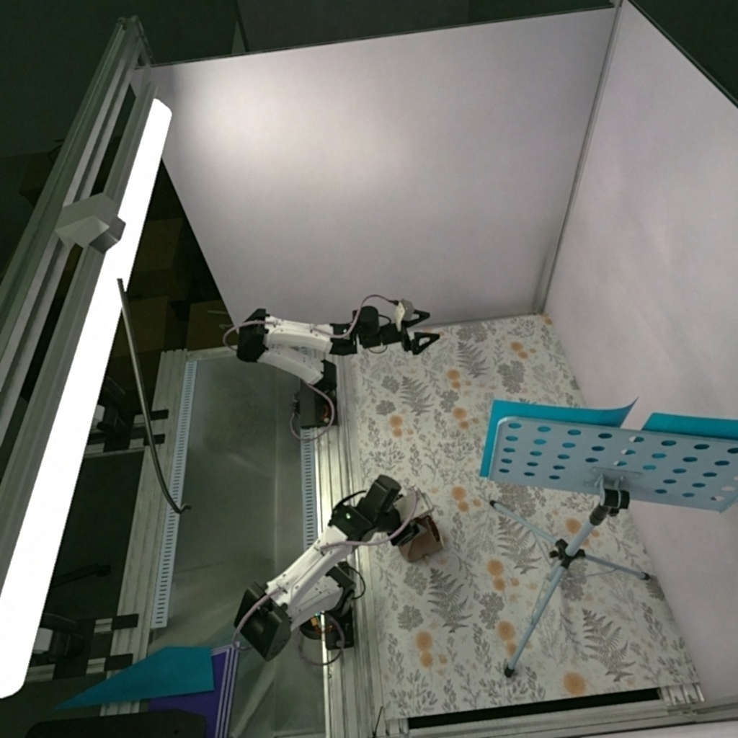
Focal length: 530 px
What's the as-the-crow-flies distance from the teal pointed sheet seen at column 193, row 667 to the light blue music stand seen at column 624, row 478? Report lengths in m.

1.05

Compute the depth difference, the teal pointed sheet seen at column 193, row 667 minus the blue sheet music seen at column 615, row 421. Report lengths in m.

0.48

How far off is the light blue music stand seen at column 624, row 478 from whoever took this picture? Report lengths in m.

0.88

